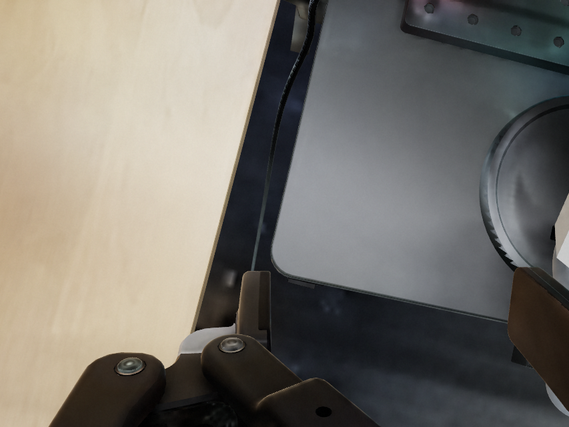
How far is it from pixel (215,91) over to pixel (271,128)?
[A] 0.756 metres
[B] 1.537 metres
A
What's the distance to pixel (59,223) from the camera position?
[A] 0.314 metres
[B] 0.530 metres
A
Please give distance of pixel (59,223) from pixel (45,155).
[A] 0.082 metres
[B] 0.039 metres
B
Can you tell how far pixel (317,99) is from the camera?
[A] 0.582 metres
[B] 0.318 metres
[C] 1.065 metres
B
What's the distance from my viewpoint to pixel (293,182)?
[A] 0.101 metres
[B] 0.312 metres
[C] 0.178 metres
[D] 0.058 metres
B
